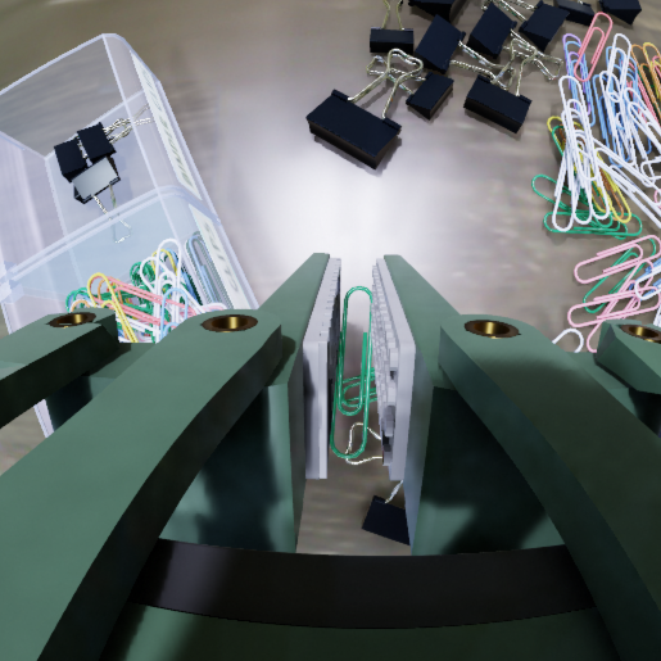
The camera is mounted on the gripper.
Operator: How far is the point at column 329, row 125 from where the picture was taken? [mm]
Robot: 163 mm from the camera.
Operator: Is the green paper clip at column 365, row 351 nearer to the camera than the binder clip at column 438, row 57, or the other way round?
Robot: The nearer one is the green paper clip.
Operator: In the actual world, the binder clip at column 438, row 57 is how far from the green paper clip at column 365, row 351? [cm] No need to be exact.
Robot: My estimate is 13 cm.
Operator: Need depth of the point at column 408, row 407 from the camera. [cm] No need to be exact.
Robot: Estimated at 6 cm.
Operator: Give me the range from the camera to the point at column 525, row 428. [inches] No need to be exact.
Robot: Maybe 1 in.
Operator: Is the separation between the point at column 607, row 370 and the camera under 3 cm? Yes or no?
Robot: No.
